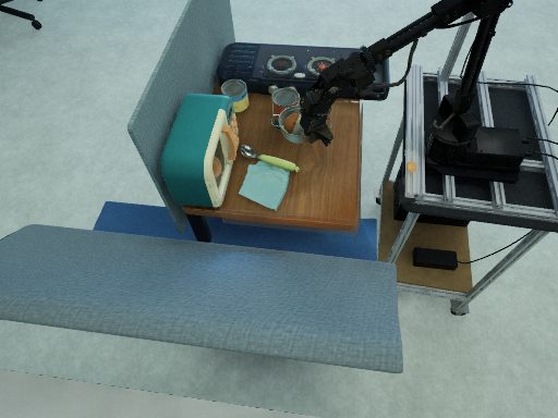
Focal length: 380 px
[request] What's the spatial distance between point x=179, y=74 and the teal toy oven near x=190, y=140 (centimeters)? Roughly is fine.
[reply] 18 cm
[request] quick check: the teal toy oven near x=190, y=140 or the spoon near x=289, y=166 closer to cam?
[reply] The teal toy oven
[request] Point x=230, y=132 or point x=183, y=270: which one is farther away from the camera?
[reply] Point x=230, y=132
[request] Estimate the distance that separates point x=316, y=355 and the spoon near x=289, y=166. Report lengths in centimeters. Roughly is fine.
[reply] 48 cm
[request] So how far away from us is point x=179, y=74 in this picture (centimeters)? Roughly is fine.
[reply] 83 cm
